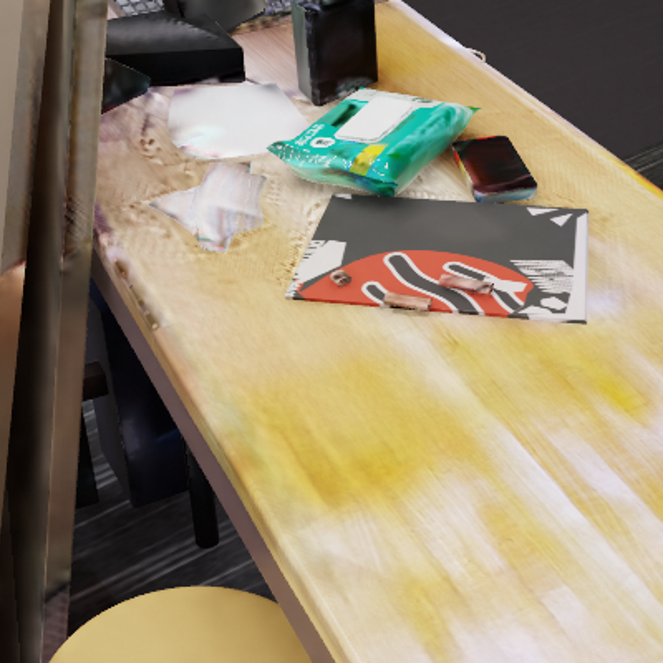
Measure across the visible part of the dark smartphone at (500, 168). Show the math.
Real size ≈ 7.5 cm
Edges: (460, 173), (525, 165)
Apparent size = √((525 - 460)² + (173 - 165)²) = 65 px
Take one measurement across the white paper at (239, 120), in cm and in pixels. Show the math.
Real size ≈ 17.5 cm
Edges: (167, 125), (303, 117)
Apparent size = √((303 - 167)² + (125 - 117)²) = 136 px
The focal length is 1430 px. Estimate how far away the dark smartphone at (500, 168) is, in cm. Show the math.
Distance from the camera = focal length · real size / apparent size = 1430 · 7.5 / 65 = 165.0 cm
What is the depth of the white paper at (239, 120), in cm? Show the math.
Distance from the camera = focal length · real size / apparent size = 1430 · 17.5 / 136 = 184.0 cm
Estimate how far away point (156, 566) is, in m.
2.54
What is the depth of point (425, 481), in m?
1.23
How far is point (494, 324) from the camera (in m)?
1.42
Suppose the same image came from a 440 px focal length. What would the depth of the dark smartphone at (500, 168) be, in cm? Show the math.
Distance from the camera = focal length · real size / apparent size = 440 · 7.5 / 65 = 50.8 cm
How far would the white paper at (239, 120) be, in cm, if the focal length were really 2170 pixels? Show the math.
Distance from the camera = focal length · real size / apparent size = 2170 · 17.5 / 136 = 279.2 cm
